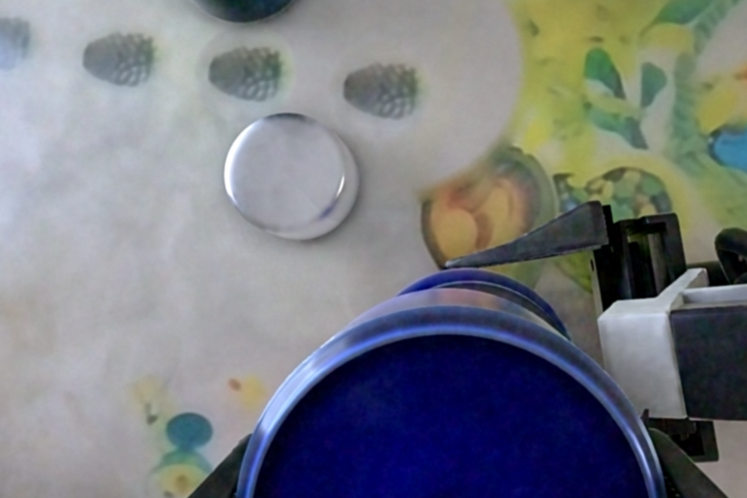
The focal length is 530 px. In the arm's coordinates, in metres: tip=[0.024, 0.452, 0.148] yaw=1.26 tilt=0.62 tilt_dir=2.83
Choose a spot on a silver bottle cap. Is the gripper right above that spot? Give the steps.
Silver bottle cap: pixel (307, 191)
Spot straight below the gripper: (451, 333)
Gap right in the picture ≈ -0.078 m
Gap up in the picture ≈ 0.077 m
Picture right, in the arm's axes = (cos(yaw), sin(yaw)) = (cos(1.26), sin(1.26)) = (0.306, 0.952)
Picture up, in the arm's axes = (-sin(yaw), cos(yaw)) = (-0.952, 0.306)
Move = gap right × picture right + gap up × picture up = -0.078 × (0.306, 0.952) + 0.077 × (-0.952, 0.306) = (-0.097, -0.051) m
New position = tip + move = (0.024, 0.452) + (-0.097, -0.051) = (-0.073, 0.401) m
Distance to move = √((-0.097)² + (-0.051)²) = 0.110 m
Lined up (within 0.02 m)? 0.110 ≥ 0.02, so no
